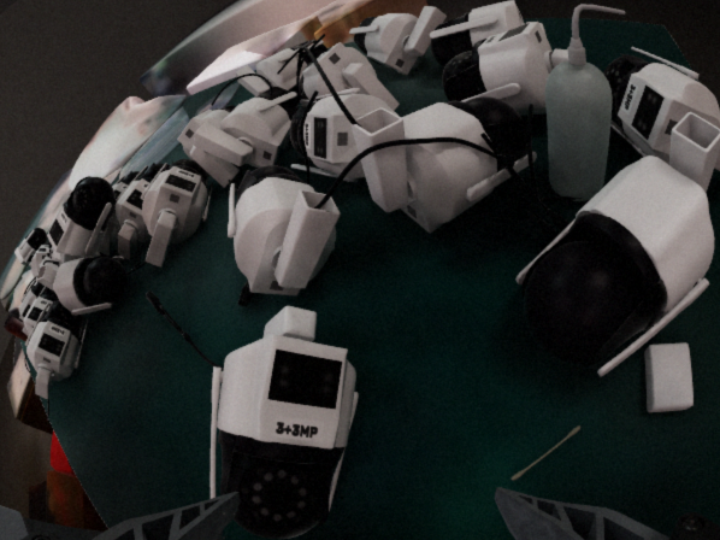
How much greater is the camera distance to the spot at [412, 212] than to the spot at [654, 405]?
19.1 centimeters

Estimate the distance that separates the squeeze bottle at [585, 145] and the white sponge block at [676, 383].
22.9 centimeters

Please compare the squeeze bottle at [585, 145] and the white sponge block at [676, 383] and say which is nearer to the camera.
The white sponge block

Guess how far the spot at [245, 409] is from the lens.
23.8 centimeters

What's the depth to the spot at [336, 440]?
25.4 centimeters

